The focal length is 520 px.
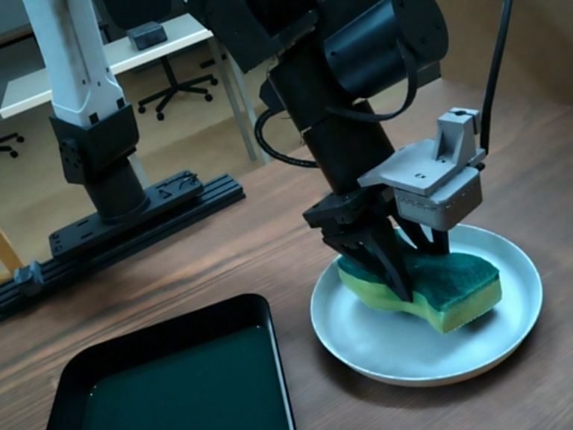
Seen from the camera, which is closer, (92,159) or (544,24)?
(92,159)

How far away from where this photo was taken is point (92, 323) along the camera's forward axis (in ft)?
1.857

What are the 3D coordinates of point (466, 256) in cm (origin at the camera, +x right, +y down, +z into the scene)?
(14.1, 3.2, 40.9)

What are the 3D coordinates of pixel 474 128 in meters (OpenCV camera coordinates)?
(0.119, -0.055, 0.331)

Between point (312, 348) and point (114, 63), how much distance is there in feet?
5.695

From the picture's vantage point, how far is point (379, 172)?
1.157 feet

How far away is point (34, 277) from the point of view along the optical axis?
0.626m

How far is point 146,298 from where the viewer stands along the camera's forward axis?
1.889 ft

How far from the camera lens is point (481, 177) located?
58.7 cm

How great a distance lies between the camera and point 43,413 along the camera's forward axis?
47.3 centimetres

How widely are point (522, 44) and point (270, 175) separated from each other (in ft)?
1.233

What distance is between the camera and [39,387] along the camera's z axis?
19.85 inches

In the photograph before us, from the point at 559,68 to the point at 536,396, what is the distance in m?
0.460

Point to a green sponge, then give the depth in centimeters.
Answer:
(449, 278), 39.1 centimeters

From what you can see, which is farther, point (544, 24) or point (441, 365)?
point (544, 24)

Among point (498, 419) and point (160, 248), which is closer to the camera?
point (498, 419)

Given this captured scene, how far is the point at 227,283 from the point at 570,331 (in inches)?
12.68

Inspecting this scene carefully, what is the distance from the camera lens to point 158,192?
68.7 centimetres
